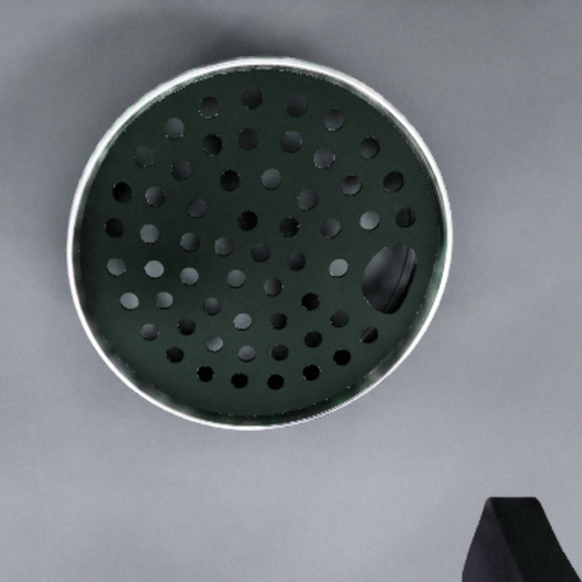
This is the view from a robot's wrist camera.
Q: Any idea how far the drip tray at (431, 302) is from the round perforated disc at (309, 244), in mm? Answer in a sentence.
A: The distance separating the drip tray at (431, 302) and the round perforated disc at (309, 244) is roughly 32 mm.
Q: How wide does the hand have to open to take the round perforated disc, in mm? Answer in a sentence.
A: To grasp the round perforated disc, the gripper must open about 83 mm.
